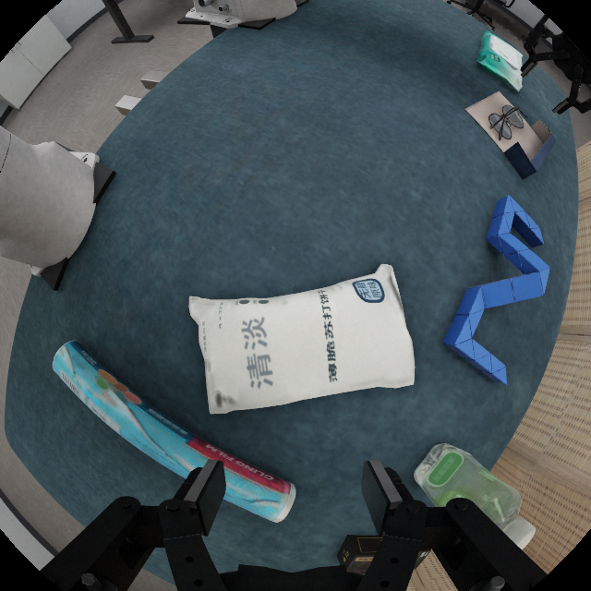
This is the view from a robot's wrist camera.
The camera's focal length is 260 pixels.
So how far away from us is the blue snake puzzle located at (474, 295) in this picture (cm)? 22.2 centimetres
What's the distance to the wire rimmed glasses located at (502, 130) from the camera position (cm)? 25.2 centimetres
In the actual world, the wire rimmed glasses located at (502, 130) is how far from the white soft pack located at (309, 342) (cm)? 43.0 centimetres
